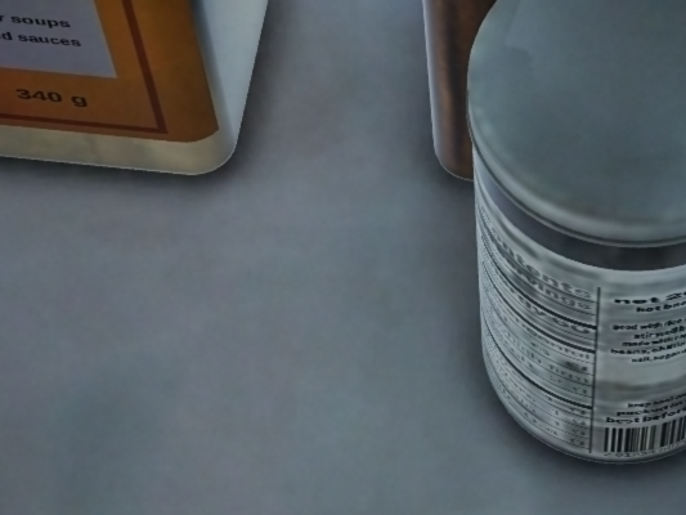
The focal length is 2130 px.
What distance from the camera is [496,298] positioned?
1.370ft

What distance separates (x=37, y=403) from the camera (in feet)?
1.54

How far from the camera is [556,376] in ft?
1.38

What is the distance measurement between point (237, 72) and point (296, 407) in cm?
7.9

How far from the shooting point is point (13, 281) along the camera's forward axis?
0.49m

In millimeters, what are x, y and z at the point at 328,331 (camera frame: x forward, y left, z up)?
(474, 3, -17)

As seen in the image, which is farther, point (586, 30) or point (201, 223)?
point (201, 223)

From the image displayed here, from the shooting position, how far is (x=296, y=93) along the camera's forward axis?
506 mm

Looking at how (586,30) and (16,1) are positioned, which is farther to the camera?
(16,1)

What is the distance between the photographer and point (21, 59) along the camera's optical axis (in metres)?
0.46

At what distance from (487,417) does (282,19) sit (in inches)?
4.63

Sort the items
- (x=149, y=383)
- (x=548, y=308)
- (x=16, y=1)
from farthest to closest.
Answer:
(x=149, y=383)
(x=16, y=1)
(x=548, y=308)

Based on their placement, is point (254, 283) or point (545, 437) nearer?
point (545, 437)

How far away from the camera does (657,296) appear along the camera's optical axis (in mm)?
384

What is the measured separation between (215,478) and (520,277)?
3.82 inches

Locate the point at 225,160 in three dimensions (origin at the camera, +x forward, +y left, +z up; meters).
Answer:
(0.492, 0.027, 0.022)

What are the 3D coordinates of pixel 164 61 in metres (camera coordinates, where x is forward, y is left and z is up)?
(0.451, 0.038, 0.042)

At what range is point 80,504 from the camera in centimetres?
45.8

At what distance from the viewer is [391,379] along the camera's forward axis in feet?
1.53

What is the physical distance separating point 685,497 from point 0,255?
165 mm

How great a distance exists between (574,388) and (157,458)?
97 mm

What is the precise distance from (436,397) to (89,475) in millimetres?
77

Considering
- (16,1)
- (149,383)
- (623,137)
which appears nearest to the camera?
(623,137)
